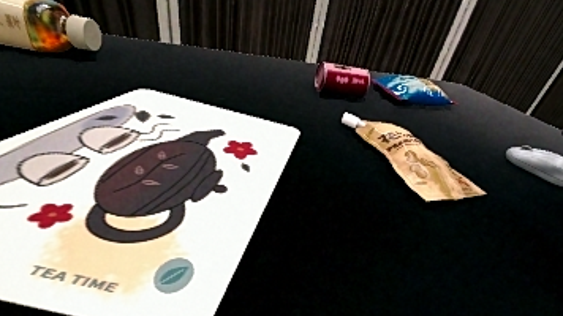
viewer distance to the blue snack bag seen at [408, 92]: 52.9 centimetres
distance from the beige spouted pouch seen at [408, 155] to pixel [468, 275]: 15.0 centimetres
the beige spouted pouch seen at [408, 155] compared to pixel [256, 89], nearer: the beige spouted pouch seen at [408, 155]
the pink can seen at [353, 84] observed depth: 48.1 centimetres
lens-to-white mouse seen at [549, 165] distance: 32.8 centimetres
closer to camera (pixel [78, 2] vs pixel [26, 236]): pixel [26, 236]
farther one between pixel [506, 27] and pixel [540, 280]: pixel [506, 27]
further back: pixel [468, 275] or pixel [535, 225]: pixel [535, 225]
